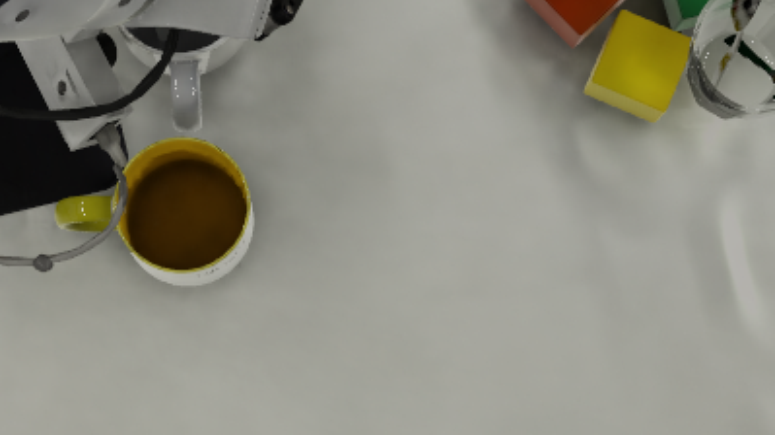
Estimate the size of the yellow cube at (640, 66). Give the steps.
True span ~ 5.0 cm
Edge pixels: (602, 50), (677, 83)
Apparent span = sqrt((677 - 602)**2 + (83 - 50)**2) = 82 px
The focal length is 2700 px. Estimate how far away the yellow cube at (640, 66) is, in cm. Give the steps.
Distance from the camera = focal length * true span / apparent span = 2700 * 5.0 / 82 = 164.6 cm
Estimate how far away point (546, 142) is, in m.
1.698
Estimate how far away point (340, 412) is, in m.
1.676
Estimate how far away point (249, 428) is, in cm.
167.5
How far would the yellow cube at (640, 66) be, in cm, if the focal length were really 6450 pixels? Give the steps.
Distance from the camera = focal length * true span / apparent span = 6450 * 5.0 / 82 = 393.3 cm
